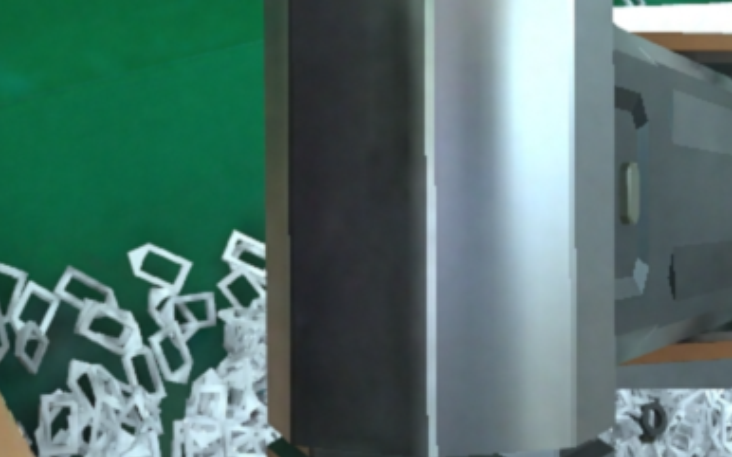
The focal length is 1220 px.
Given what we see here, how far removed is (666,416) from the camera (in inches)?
18.01

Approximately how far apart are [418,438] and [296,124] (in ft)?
0.115

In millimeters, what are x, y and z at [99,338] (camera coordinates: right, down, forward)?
(-79, 33, 365)

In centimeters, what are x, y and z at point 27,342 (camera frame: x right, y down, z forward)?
(-9.9, 3.3, 36.0)

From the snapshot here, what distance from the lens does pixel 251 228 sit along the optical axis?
0.408 meters

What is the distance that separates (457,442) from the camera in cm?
12.2

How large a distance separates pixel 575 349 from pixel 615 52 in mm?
45

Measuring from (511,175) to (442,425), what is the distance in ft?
0.086

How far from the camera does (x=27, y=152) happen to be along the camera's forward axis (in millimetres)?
376

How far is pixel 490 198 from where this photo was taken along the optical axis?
0.123 meters

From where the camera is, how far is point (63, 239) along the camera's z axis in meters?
0.374

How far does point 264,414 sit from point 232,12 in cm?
15.3

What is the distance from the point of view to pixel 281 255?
0.440ft

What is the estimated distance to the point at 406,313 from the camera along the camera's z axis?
0.123m

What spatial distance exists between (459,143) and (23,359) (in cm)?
25.3

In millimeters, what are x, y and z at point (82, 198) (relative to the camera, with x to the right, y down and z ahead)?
(-88, -9, 381)

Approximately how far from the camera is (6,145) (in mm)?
373
